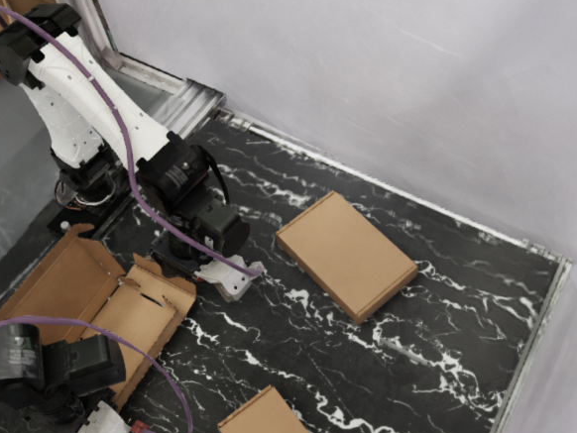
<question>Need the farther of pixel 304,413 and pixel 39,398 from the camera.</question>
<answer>pixel 304,413</answer>
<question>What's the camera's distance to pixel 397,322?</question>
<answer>100.5cm</answer>
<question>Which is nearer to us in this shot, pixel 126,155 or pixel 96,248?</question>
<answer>pixel 126,155</answer>
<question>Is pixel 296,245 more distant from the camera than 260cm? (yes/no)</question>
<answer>no</answer>
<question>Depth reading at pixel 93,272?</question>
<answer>100.0cm</answer>
